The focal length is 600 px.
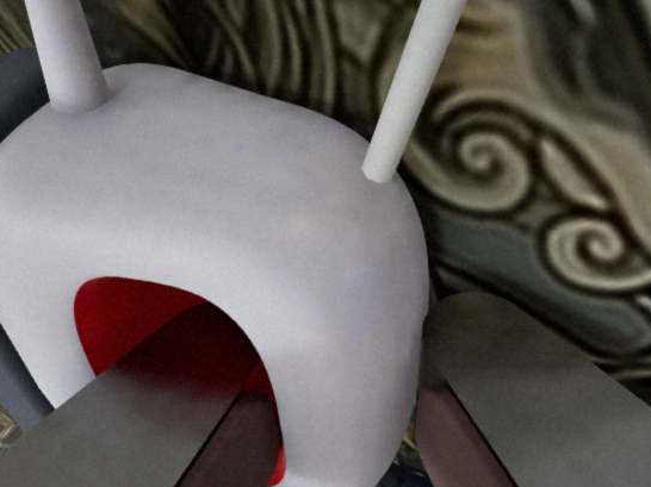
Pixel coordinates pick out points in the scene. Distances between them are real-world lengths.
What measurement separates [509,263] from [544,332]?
0.020 metres

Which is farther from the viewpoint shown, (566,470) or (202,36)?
(202,36)

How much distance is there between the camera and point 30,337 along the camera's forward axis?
10.9 cm

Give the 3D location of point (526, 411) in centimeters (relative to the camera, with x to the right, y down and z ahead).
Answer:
(3.3, 2.7, 9.7)

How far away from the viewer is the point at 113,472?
94 millimetres

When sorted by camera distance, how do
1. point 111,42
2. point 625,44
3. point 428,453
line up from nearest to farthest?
point 625,44, point 428,453, point 111,42

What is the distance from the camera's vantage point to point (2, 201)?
9.2 cm

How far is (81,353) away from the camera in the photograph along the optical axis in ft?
0.365

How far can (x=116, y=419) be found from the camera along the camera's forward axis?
10.0 centimetres

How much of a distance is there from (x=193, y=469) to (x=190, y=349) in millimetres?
23

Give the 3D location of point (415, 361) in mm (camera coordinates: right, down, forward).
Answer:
(17, 23, 114)

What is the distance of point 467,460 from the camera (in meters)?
0.097

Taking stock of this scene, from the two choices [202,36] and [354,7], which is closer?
[354,7]

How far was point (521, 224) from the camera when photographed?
115 millimetres

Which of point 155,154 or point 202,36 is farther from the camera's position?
point 202,36

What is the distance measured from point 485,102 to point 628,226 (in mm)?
33

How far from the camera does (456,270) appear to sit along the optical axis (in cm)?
13.2

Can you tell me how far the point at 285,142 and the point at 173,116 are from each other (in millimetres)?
20

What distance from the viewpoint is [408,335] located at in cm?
10.3

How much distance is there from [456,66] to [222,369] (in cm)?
6.6

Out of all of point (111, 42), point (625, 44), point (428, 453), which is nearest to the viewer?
point (625, 44)

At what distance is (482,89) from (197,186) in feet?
0.166

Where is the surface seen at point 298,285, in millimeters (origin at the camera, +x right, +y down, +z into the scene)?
(-4, 6, 86)
